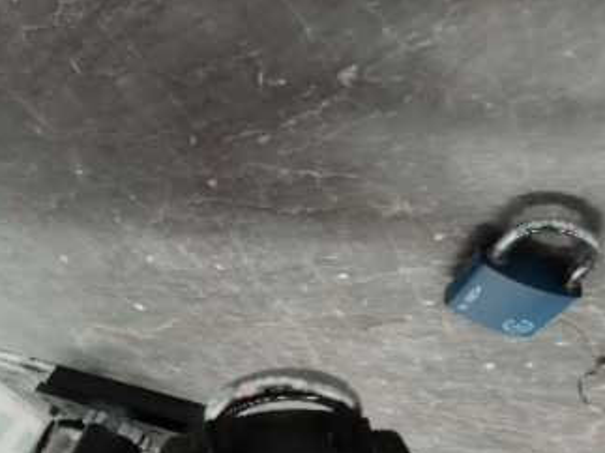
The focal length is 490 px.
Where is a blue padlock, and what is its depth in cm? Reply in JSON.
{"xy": [508, 302], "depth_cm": 18.1}
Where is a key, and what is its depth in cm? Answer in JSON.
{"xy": [604, 371], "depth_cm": 21.1}
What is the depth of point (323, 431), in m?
0.089
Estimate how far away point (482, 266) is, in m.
0.176
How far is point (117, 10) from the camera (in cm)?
16.9
